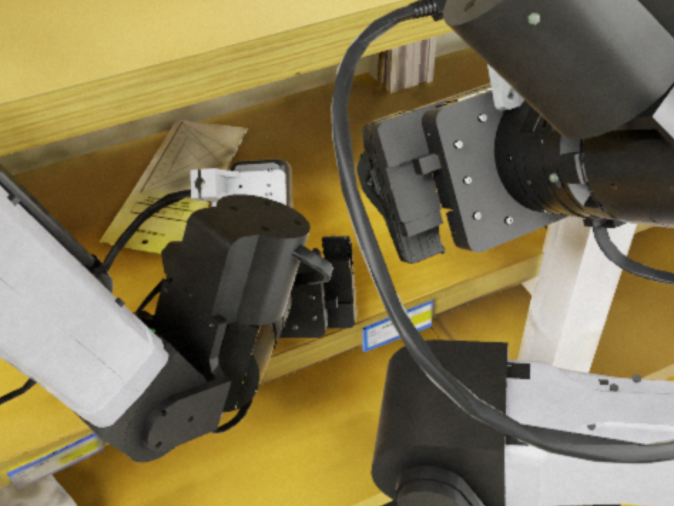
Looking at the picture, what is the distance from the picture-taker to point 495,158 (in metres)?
0.367

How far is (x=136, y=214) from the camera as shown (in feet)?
2.432

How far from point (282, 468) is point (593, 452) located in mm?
672

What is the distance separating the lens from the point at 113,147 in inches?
32.16

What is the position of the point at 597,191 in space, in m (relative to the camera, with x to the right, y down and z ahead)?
(0.096, -0.023, 0.315)

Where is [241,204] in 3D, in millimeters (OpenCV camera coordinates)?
(-56, -29, 495)

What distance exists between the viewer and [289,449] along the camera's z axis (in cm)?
89.8

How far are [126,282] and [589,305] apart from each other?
0.388 metres

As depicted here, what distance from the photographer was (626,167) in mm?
295

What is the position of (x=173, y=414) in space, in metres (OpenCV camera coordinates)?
(-0.087, 0.086, 0.447)

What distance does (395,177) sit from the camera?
14.63 inches

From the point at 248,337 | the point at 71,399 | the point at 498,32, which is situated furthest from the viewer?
the point at 248,337

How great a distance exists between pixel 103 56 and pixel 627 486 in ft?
1.120

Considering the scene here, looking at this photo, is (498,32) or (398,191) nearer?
(498,32)

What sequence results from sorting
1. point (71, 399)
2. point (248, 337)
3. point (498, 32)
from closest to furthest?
point (498, 32) → point (71, 399) → point (248, 337)

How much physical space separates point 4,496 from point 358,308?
1.294 feet

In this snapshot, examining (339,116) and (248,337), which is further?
(248,337)

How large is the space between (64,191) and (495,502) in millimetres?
508

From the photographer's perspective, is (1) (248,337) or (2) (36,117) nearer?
(2) (36,117)

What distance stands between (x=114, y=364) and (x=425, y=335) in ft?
2.119

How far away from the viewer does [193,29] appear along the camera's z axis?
0.461 m

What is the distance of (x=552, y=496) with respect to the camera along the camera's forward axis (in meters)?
0.421

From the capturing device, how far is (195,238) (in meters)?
0.466
